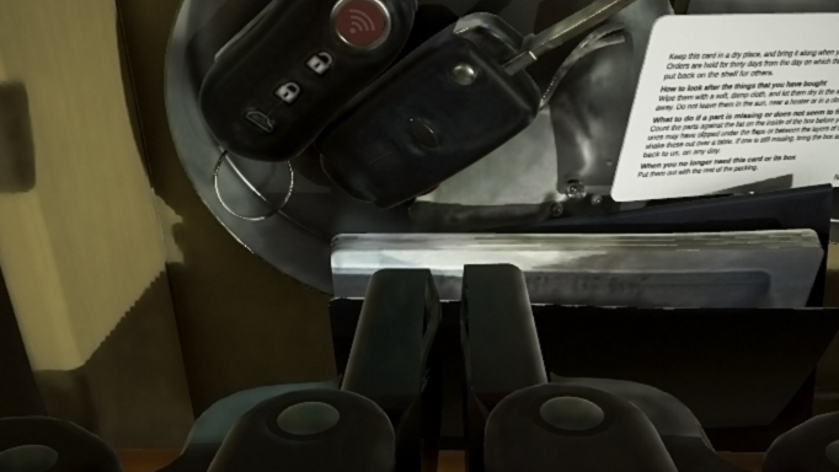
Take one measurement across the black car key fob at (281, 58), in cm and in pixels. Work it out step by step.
Actual size ≈ 3.1 cm
Edges: (242, 29), (344, 106)
Apparent size = √((344 - 242)² + (106 - 29)²) = 128 px
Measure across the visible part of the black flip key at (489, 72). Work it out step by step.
Actual size ≈ 3.2 cm
Edges: (454, 22), (527, 126)
Apparent size = √((527 - 454)² + (126 - 22)²) = 127 px
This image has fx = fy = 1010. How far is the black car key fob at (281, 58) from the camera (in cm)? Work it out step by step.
Depth = focal length · actual size / apparent size = 1010 · 3.1 / 128 = 24.5 cm
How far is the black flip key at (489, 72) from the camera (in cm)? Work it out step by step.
Depth = focal length · actual size / apparent size = 1010 · 3.2 / 127 = 25.4 cm
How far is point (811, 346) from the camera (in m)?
0.255
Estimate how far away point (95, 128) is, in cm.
24.5
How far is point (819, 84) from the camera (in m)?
0.258
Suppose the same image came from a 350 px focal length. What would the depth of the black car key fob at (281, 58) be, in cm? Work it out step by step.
Depth = focal length · actual size / apparent size = 350 · 3.1 / 128 = 8.5 cm
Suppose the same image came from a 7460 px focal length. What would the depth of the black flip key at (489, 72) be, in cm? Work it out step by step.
Depth = focal length · actual size / apparent size = 7460 · 3.2 / 127 = 188.0 cm
